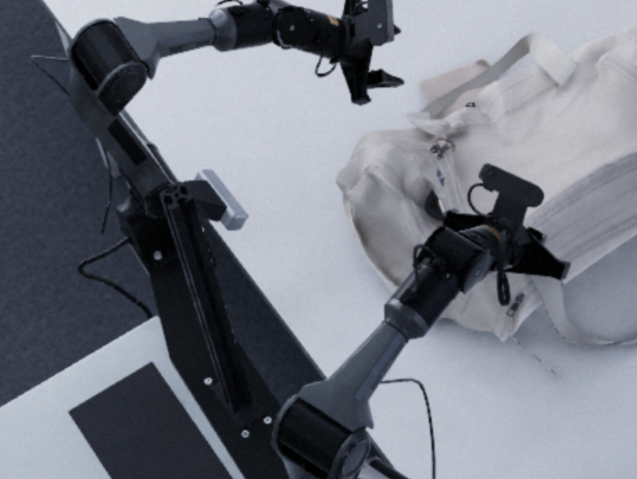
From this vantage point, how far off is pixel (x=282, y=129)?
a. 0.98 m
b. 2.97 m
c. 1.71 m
b
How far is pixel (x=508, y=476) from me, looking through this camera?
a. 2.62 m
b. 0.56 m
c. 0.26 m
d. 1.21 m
a
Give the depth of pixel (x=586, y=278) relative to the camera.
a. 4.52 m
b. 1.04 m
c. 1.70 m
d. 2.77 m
d
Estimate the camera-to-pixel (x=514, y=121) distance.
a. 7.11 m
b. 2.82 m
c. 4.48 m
b
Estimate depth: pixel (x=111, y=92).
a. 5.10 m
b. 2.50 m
b
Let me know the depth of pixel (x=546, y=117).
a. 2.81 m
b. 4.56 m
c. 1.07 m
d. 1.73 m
a
